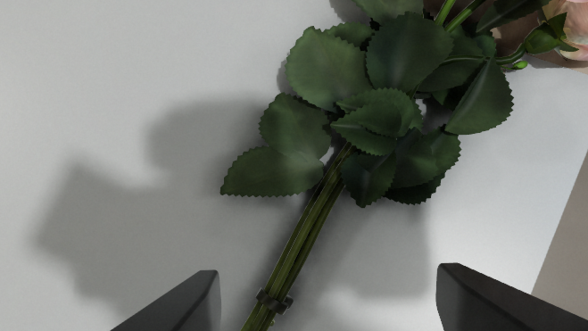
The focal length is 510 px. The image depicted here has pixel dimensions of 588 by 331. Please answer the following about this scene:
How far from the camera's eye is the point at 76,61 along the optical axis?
0.32 m

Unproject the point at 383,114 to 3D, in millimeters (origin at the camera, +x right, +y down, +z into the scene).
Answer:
(42, -24, 241)

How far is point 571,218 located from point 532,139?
2.647 feet

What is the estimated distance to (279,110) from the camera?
0.28 meters

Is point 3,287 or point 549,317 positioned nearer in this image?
point 549,317

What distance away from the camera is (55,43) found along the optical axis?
0.32 meters

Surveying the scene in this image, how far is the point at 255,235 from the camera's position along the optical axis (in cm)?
29.1

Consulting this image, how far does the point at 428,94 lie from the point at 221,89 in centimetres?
12.0

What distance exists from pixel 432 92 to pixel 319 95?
2.44 inches

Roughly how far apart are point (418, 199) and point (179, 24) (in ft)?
0.58

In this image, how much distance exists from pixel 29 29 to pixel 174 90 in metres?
0.11

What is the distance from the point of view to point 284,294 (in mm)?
269

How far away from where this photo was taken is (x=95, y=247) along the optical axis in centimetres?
30.0

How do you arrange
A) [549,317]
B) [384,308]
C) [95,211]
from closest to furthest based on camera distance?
[549,317]
[384,308]
[95,211]

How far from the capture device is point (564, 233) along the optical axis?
97.5 cm

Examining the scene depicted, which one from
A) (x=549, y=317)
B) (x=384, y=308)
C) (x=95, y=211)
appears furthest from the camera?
(x=95, y=211)

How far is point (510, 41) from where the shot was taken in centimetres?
28.9

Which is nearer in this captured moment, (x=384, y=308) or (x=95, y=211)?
(x=384, y=308)

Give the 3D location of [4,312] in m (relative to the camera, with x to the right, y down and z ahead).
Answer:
(-0.177, 0.090, 0.302)

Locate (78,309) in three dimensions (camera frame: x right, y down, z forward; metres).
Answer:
(-0.129, 0.086, 0.297)

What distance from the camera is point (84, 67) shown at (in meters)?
0.32

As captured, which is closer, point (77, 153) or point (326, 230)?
point (326, 230)

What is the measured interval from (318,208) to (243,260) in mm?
58
